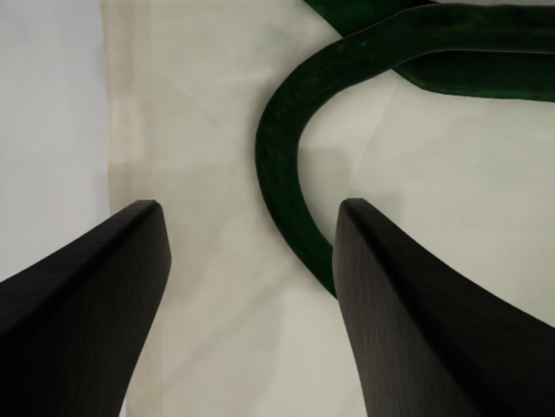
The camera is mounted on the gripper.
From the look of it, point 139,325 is 7.5 cm from the camera.
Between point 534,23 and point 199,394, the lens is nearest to point 534,23.
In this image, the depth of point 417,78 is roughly 12.4 cm.
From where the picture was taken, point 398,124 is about 13.7 cm away.
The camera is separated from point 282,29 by 11.6 cm.
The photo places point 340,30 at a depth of 11.6 cm.
